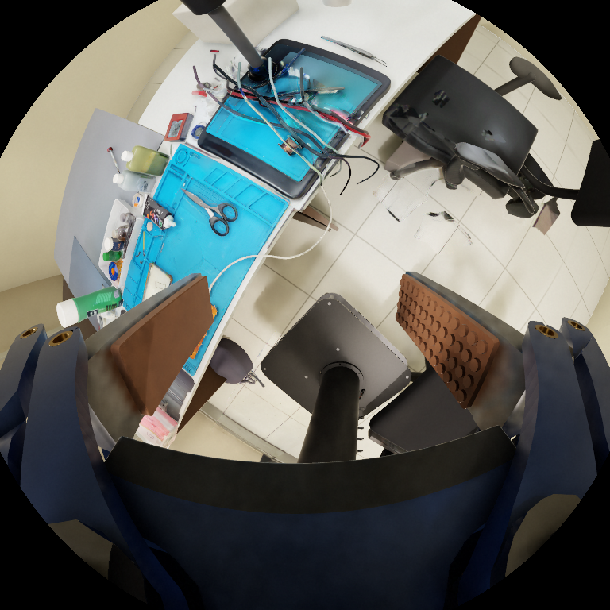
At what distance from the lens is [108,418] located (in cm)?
3.1

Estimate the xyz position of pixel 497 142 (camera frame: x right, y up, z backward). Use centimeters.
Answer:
(69.1, 58.3, -48.2)

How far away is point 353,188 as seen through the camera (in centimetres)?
106.9

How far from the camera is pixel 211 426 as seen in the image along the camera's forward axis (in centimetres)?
153.5

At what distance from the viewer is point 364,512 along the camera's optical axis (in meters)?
0.013

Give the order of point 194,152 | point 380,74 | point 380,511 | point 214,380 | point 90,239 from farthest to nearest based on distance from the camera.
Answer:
point 214,380 → point 90,239 → point 194,152 → point 380,74 → point 380,511

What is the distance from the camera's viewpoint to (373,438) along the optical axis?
2.757 ft

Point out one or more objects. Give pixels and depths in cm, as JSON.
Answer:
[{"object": "blue silicone work mat", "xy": [252, 198], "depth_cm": 38.4}]

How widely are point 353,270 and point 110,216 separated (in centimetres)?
107.5

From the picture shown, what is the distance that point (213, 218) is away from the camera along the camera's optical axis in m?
0.402

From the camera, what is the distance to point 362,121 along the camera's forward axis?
308 millimetres

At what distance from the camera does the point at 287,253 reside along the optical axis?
1.235 m

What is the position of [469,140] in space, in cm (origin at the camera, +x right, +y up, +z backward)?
(56.0, 56.0, -50.9)

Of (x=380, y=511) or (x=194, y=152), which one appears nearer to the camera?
(x=380, y=511)

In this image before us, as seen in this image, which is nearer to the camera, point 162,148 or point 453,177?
point 162,148

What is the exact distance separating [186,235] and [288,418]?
4.861 feet

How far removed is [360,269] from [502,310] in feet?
3.020

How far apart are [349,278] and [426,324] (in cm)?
115.8
